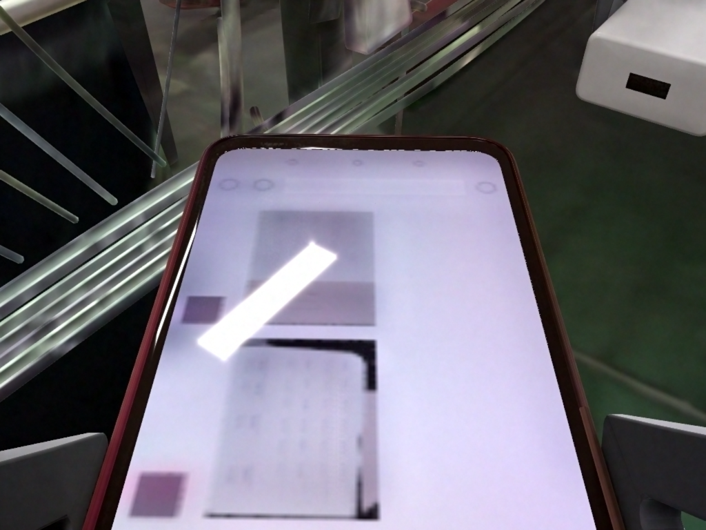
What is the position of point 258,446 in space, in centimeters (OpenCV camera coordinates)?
(-1.5, 2.9, 10.3)

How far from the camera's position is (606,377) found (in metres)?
1.144

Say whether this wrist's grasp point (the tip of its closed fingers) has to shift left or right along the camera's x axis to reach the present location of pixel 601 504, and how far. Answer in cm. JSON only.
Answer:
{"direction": "right", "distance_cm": 3.6}

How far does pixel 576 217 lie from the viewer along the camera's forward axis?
1.457m

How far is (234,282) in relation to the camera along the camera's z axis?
0.130 m

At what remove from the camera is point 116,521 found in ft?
0.310

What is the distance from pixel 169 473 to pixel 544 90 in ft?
6.304

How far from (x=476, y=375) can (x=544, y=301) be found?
0.076ft

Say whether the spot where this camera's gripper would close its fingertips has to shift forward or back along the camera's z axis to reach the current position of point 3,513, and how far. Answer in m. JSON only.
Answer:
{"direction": "back", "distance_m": 0.031}

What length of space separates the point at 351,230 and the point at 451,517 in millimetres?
66

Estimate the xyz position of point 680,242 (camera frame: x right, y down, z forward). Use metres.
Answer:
(0.700, -0.048, 1.393)

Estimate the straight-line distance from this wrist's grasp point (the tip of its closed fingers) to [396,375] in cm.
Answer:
1.7

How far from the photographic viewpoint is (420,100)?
1826mm

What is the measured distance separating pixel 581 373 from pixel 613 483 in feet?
3.694

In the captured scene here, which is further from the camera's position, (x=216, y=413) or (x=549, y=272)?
(x=549, y=272)

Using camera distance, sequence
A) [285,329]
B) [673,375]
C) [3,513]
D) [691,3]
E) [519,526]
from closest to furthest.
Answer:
[3,513] → [519,526] → [285,329] → [691,3] → [673,375]

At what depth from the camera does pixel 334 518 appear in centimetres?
9.5

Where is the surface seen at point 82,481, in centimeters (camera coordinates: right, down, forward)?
(-3.9, 3.1, 9.3)

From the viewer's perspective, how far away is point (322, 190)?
15.2cm

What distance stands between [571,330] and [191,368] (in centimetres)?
119.5

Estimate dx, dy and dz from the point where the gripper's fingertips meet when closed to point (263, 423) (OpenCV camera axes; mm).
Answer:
(-15, -6, 2)

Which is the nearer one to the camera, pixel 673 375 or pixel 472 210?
pixel 472 210

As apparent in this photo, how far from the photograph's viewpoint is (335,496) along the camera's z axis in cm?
9.7

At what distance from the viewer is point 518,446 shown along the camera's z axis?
10.4 centimetres

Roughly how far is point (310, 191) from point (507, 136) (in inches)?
63.99

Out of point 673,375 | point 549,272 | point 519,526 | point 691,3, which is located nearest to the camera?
point 519,526

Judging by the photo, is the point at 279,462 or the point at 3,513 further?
the point at 279,462
